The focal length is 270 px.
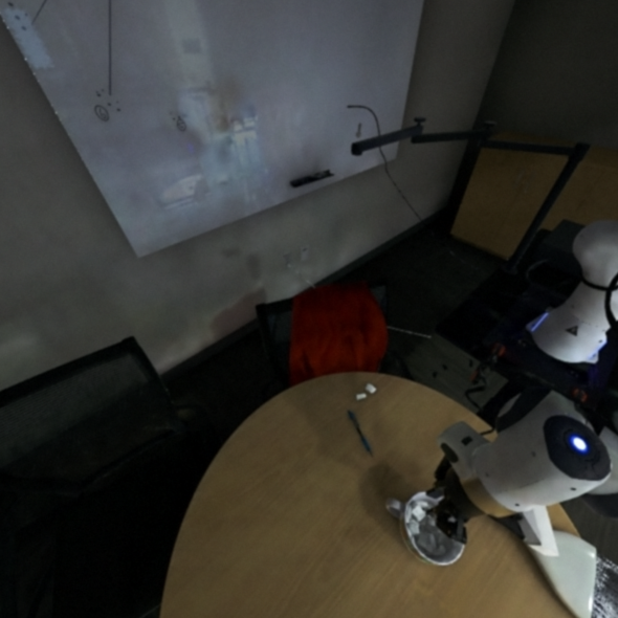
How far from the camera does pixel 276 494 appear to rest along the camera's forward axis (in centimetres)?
70.0

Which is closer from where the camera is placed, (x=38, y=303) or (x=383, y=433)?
(x=383, y=433)

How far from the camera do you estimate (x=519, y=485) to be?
1.118 feet

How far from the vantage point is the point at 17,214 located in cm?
91.9

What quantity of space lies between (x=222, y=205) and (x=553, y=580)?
158.3 cm

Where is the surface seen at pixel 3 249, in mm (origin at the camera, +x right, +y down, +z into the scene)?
(-1027, -203, 946)

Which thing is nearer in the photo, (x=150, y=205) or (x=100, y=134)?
(x=100, y=134)

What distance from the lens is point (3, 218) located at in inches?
35.62

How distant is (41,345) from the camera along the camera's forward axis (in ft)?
3.874

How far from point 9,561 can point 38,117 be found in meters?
1.221

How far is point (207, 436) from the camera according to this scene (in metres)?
0.913

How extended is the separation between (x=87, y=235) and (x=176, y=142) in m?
0.495

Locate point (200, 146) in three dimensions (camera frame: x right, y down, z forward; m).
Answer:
(-0.441, -0.672, 1.122)

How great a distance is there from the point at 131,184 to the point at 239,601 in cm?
128.0

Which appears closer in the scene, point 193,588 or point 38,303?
point 193,588

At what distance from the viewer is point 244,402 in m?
1.644

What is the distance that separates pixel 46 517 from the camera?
130.2 cm
